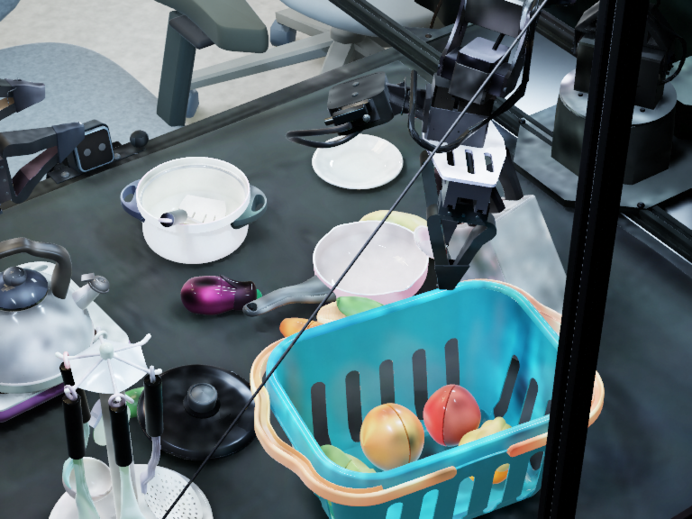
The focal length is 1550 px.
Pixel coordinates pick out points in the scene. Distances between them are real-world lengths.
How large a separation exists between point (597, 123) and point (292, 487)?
1.759 feet

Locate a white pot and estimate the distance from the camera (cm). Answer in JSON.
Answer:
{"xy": [219, 180], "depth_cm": 161.5}

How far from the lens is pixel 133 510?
1.215 meters

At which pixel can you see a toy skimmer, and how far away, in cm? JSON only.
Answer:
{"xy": [154, 407], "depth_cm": 118.5}

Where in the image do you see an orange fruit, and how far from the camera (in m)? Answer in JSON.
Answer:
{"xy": [388, 423], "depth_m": 1.311}

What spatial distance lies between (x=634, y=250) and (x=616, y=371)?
0.601ft

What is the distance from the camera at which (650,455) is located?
136.5cm

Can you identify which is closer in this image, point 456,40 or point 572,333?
point 572,333

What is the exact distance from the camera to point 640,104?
1.619 m

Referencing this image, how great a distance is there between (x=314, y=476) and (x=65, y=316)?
1.039 ft

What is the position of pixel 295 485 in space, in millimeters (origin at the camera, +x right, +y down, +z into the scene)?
(-43, 195, 1337)

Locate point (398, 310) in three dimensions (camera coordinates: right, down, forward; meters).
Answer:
(0.045, 0.043, 1.318)

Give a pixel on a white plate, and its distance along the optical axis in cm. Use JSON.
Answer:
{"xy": [339, 168], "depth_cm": 168.7}

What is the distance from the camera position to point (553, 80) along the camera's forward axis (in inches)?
72.05

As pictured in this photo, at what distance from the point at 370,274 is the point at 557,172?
252mm

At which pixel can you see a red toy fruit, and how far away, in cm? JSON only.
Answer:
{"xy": [453, 413], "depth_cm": 133.4}

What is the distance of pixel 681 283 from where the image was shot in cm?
154.3

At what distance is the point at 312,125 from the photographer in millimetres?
1755

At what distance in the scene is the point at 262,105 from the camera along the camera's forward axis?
5.863 feet

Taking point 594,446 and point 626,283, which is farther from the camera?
point 626,283

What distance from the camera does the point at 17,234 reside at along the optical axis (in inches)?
63.06

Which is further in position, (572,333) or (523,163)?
(523,163)

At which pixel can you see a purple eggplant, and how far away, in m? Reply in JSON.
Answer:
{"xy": [223, 297], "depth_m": 1.489}
